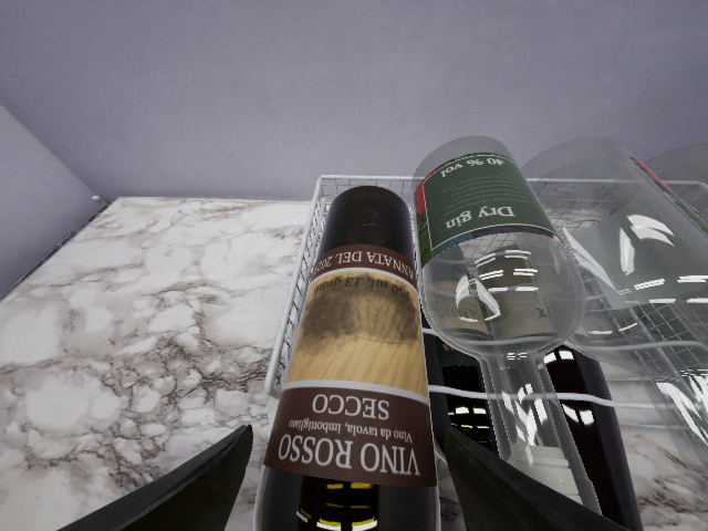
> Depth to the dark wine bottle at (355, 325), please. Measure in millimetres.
Close to 105 mm.
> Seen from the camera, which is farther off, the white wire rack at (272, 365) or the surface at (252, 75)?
Farther: the surface at (252, 75)
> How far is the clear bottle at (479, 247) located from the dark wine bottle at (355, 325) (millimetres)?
Looks like 81 mm.
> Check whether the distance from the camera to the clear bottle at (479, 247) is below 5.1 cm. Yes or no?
no
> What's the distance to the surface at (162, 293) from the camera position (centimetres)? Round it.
I'd say 33 cm.
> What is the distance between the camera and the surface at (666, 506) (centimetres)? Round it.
Close to 20 cm.
